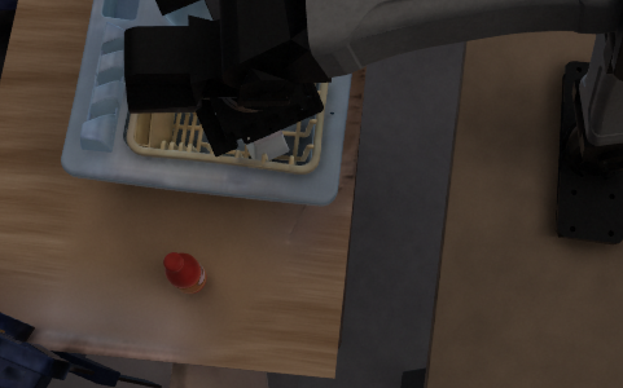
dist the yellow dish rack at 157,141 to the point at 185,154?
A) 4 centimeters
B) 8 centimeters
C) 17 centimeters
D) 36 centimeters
A
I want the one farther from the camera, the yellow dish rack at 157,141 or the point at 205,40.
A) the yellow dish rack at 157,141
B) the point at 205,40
A
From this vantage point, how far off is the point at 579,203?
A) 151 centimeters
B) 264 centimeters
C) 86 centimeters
C
